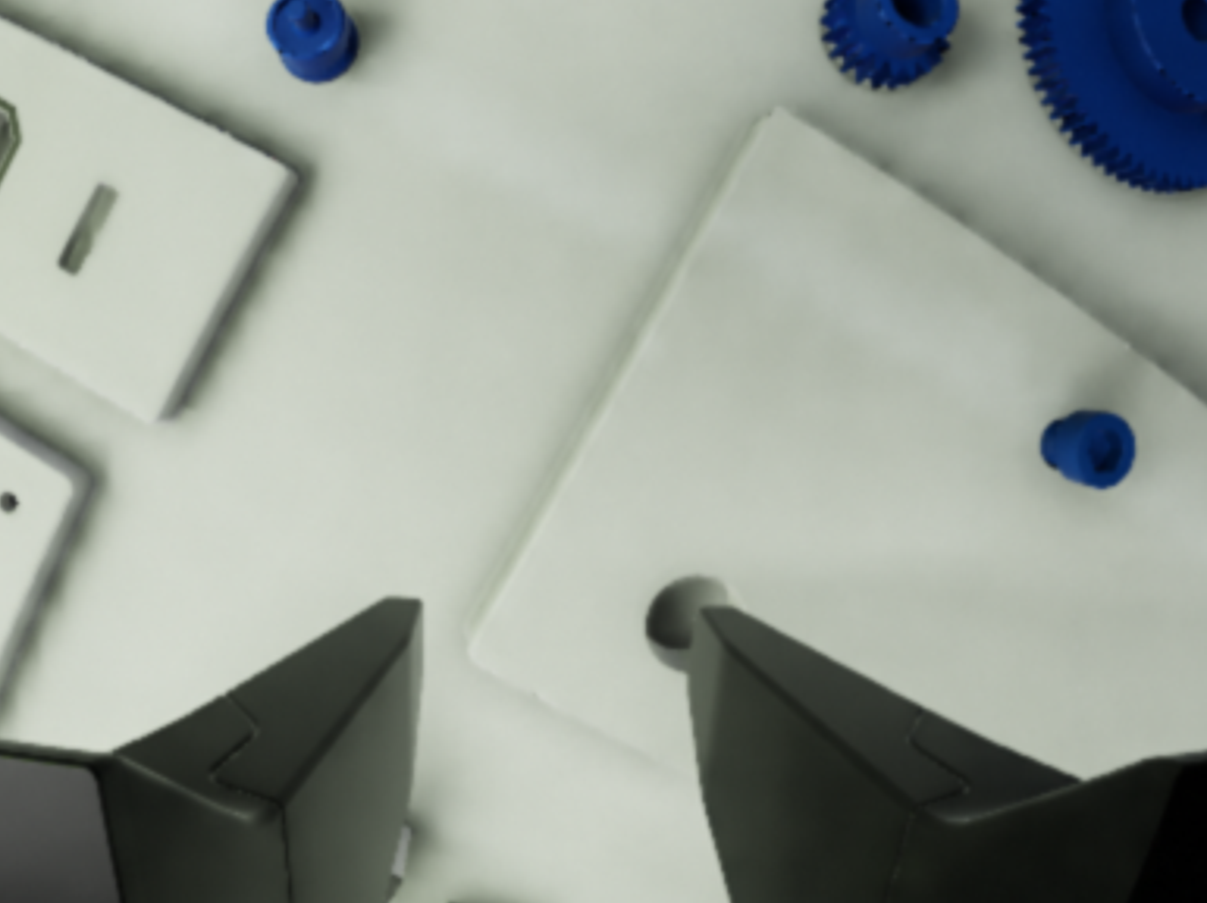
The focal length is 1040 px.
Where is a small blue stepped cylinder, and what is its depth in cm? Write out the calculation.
Position in the image: (324, 32)
Opposite edges: (279, 56), (344, 12)
Apparent size = sqrt((344 - 279)**2 + (56 - 12)**2) = 78 px
Actual size ~ 1.3 cm
Distance from the camera = focal length * actual size / apparent size = 1040 * 1.3 / 78 = 17.3 cm
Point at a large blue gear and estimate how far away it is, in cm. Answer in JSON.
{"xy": [1120, 20], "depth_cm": 15.8}
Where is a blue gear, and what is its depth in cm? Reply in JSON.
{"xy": [910, 7], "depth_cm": 16.5}
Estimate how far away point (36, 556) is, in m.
0.172
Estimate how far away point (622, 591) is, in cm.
16.7
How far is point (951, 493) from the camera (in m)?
0.166
